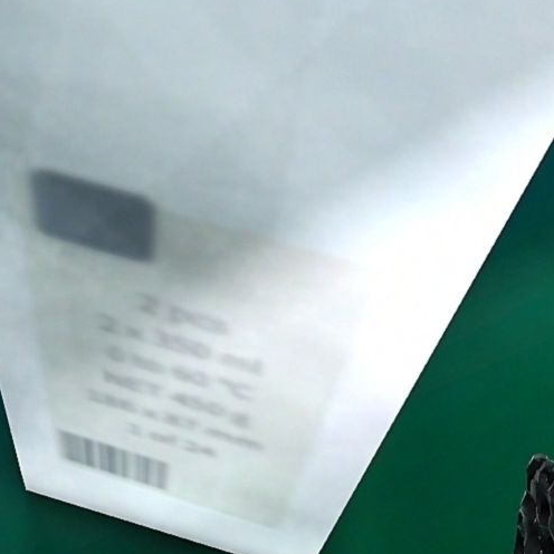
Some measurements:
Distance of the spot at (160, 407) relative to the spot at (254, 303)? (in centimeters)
approx. 5.4 cm
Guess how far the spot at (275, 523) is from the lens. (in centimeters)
approx. 24.1 cm
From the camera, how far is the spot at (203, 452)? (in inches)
approx. 8.5 in
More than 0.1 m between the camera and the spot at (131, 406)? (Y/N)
Y
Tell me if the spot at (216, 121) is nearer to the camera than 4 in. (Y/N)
N
